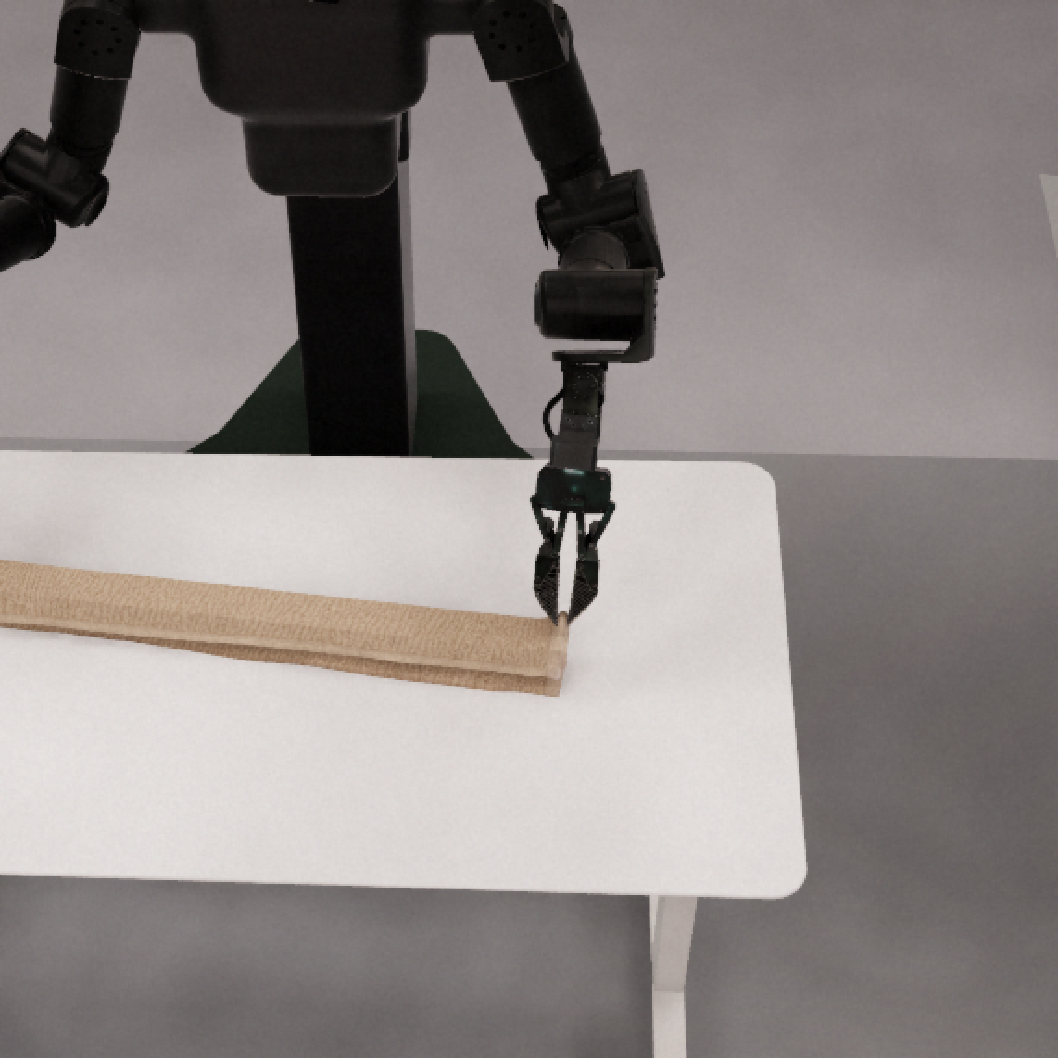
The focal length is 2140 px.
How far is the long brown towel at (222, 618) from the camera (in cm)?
243.7
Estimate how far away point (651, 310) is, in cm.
225.8
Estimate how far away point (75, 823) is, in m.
2.28
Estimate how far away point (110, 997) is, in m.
3.02
